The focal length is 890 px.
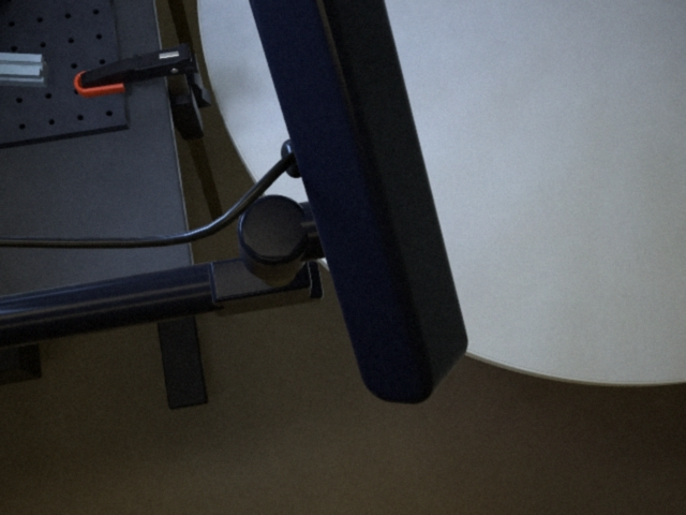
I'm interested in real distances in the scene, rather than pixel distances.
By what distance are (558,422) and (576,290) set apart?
761mm

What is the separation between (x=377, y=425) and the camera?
62.75 inches

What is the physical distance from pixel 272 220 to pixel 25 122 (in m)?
0.54

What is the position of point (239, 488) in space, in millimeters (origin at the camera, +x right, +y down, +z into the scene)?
(-181, 404, 1554)

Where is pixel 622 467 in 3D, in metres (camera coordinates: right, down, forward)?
(0.503, 0.378, 1.599)

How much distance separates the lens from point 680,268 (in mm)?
927

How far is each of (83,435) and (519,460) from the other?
2.546ft

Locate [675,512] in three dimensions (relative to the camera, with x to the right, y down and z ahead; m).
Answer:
(0.594, 0.454, 1.584)

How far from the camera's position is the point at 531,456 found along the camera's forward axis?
1595 mm

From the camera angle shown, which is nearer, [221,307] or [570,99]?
[221,307]

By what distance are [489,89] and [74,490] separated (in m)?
1.03

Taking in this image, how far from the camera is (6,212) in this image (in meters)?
0.78

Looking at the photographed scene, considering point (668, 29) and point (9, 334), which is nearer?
point (9, 334)

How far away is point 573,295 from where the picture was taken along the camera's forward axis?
0.91 m

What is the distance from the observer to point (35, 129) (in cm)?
78.4

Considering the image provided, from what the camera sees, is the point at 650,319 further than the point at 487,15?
No

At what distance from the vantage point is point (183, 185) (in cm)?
168.7

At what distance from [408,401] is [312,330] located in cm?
132.0

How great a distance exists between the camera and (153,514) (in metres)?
1.53

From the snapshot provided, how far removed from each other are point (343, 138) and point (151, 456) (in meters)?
1.38

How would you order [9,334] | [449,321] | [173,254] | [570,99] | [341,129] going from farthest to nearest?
[570,99] > [173,254] > [9,334] > [449,321] > [341,129]

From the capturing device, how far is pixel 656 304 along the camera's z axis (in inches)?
36.06

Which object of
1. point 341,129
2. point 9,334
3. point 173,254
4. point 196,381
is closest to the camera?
point 341,129
